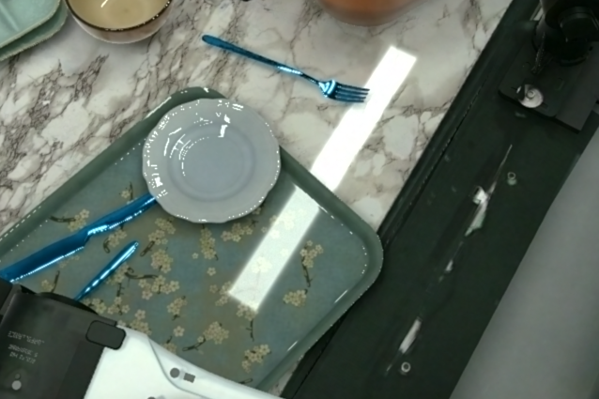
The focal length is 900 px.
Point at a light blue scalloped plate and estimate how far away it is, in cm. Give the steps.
Position in the image: (227, 169)
Opposite edges: (142, 161), (279, 161)
Apparent span = 279 - 142 = 137 px
True span ≈ 14.8 cm
Distance = focal length · true span / apparent span = 900 · 14.8 / 137 = 97.2 cm
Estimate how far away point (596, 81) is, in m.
1.04
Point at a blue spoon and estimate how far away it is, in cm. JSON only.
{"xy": [119, 258], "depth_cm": 94.2}
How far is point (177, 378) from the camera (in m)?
0.46
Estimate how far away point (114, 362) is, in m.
0.46
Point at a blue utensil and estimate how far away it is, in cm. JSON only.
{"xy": [21, 270], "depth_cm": 93.8}
